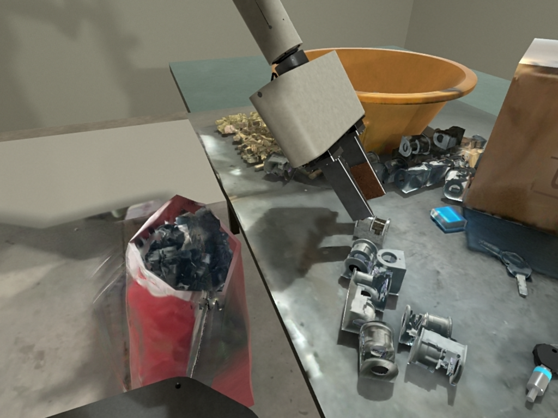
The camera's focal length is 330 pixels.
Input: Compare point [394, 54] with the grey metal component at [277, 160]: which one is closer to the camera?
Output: The grey metal component at [277, 160] is closest.
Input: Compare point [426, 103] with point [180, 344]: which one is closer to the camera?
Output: Point [426, 103] is closest.
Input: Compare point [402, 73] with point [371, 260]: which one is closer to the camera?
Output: Point [371, 260] is closest.
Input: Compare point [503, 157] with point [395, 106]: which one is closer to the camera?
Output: Point [503, 157] is closest.
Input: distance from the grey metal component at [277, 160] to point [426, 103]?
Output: I get 0.230m.
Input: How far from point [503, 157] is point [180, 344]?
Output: My estimate is 0.624m.
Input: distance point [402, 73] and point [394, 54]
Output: Close to 0.046m.
